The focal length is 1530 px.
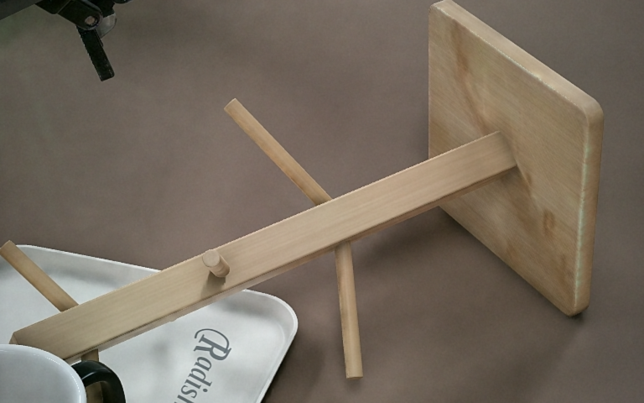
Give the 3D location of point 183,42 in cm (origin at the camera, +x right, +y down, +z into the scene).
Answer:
(-11.4, -13.0, 125.0)

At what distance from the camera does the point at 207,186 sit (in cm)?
108.2

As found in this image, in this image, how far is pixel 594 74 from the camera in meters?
1.210

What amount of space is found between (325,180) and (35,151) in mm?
215

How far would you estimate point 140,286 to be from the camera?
0.854 metres

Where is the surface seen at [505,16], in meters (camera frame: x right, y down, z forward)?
(0.155, -0.156, 1.288)

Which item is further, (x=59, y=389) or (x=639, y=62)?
(x=639, y=62)

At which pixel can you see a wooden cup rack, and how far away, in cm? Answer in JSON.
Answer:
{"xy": [485, 158], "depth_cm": 94.6}

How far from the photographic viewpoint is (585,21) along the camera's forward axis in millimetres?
1281

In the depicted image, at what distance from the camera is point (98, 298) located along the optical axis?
84.5 cm

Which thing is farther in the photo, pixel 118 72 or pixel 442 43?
pixel 118 72

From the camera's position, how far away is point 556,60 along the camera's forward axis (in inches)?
48.37

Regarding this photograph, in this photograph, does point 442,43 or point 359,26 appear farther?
point 359,26

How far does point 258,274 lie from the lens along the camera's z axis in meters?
0.877

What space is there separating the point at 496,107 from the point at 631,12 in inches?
15.40

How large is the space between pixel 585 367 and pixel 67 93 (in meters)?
0.477

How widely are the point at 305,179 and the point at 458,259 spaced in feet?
0.499

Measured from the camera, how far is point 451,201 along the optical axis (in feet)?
3.423
